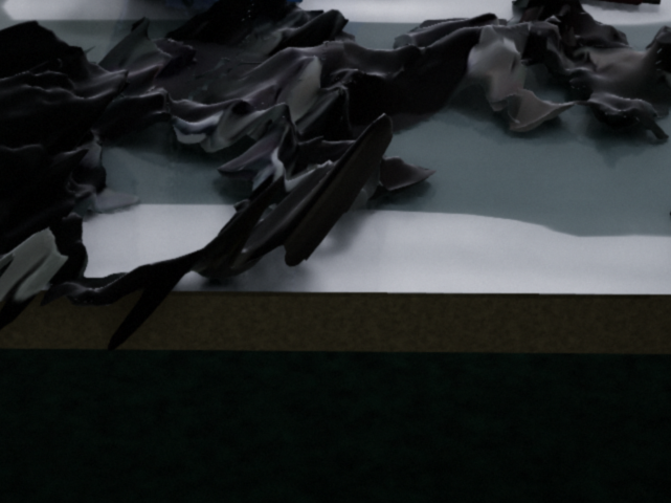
The extra depth of the surface at (326, 66) over the pointed dark grey scrap at (332, 187) is 17.0 centimeters.
From where the picture was taken, the surface at (248, 381) is about 207.7 centimeters away.
Along the camera's viewing axis, the surface at (407, 94) is 99.6 centimeters out.
